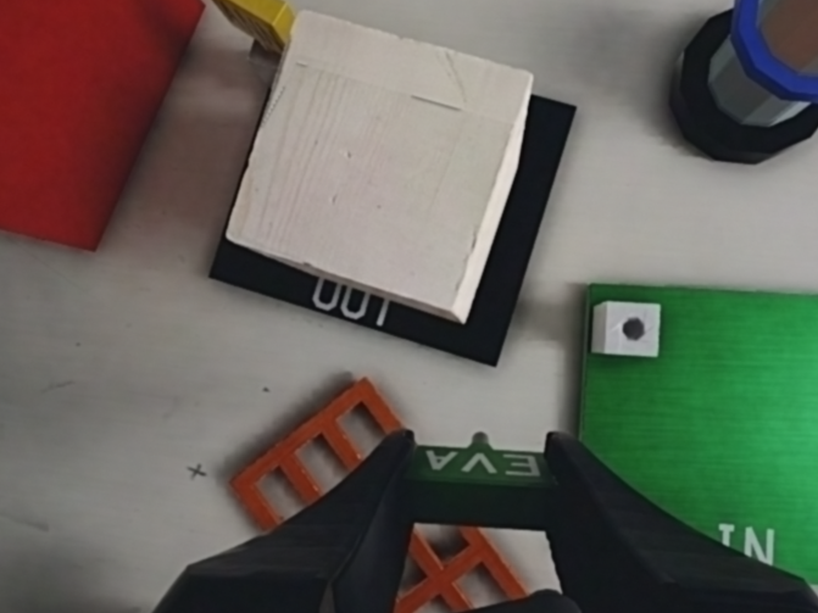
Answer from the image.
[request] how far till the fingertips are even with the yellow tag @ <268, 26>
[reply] Roughly 9.6 centimetres.
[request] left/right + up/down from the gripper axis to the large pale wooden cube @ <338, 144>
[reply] Go 4.5 centimetres to the left and 8.2 centimetres up.
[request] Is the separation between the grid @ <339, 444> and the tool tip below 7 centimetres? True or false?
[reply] False.
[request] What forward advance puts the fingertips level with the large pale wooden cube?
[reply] I'd say 5.0 centimetres.
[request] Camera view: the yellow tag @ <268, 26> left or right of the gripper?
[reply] My answer: left.
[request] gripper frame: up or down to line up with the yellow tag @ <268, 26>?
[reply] To aim directly at the yellow tag @ <268, 26>, the end effector must shift, in its own frame, up.
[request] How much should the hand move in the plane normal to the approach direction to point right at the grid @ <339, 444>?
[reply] The in-plane displacement from the gripper axis to the grid @ <339, 444> amounts to 6.4 centimetres to the left and 4.9 centimetres down.
